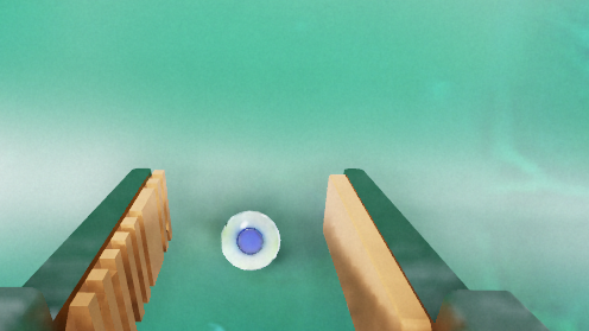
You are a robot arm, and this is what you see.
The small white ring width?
1.4 cm
